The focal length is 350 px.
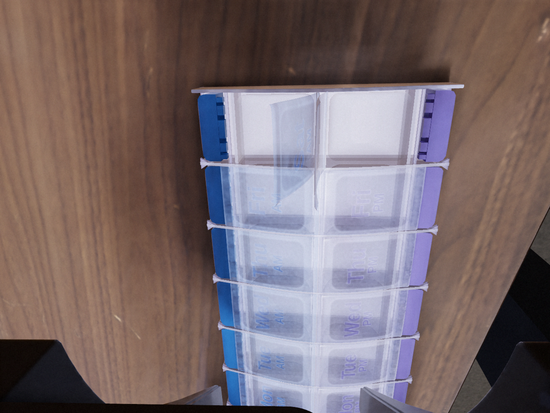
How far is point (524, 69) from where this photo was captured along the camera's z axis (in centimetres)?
15.0

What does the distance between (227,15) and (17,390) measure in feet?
0.502

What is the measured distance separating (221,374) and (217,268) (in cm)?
9.6

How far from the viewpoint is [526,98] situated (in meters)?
0.154

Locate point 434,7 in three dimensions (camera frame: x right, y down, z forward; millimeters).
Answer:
(66, -82, 144)

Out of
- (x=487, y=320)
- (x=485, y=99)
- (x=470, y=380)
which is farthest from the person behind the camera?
(x=470, y=380)

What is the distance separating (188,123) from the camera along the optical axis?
0.173m

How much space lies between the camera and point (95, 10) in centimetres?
15.8

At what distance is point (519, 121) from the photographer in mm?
158

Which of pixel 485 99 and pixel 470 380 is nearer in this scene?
pixel 485 99

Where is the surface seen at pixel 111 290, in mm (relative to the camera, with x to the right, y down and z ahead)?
(-103, 53, 218)

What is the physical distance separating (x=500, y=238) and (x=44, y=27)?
24.7 centimetres

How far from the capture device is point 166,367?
0.785ft

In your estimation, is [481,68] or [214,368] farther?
[214,368]

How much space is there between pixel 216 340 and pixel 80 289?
0.092m

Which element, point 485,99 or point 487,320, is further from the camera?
point 487,320

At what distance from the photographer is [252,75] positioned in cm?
16.1

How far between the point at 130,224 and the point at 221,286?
6.4 cm

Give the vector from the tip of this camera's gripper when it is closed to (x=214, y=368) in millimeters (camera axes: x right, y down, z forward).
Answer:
(-48, 29, 86)

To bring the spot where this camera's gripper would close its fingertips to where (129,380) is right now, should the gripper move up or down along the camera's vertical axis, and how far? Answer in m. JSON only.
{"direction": "down", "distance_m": 0.043}

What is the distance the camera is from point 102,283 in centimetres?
21.7

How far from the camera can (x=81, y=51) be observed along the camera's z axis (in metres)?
0.165

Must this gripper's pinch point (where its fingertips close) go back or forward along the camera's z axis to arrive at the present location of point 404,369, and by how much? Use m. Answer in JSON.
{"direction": "forward", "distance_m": 0.049}

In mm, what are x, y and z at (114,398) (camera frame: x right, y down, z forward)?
(-119, 142, 257)

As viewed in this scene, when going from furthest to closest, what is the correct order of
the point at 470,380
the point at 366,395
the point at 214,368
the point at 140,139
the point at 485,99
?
the point at 470,380 > the point at 214,368 > the point at 140,139 > the point at 485,99 > the point at 366,395

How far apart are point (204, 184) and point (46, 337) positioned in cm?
16.7

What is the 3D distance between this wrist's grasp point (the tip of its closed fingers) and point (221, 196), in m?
0.094
